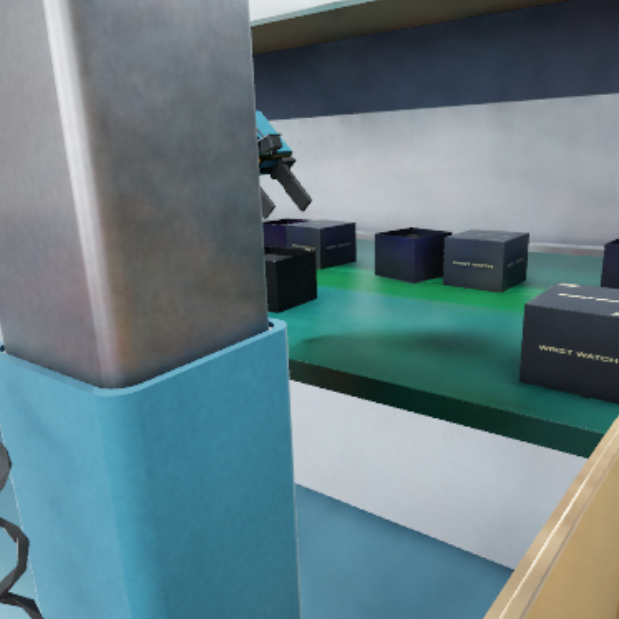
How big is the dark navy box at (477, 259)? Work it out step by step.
True size ~ 12.7 cm
Edges: (443, 257), (527, 263)
Apparent size = sqrt((527 - 443)**2 + (263 - 257)**2) = 84 px
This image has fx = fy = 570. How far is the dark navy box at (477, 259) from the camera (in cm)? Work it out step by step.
Depth = focal length * true size / apparent size = 570 * 12.7 / 84 = 86.2 cm
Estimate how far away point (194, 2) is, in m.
0.285
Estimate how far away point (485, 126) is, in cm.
110.9
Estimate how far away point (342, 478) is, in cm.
157.9
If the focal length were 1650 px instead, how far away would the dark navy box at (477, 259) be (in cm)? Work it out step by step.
Depth = focal length * true size / apparent size = 1650 * 12.7 / 84 = 249.5 cm
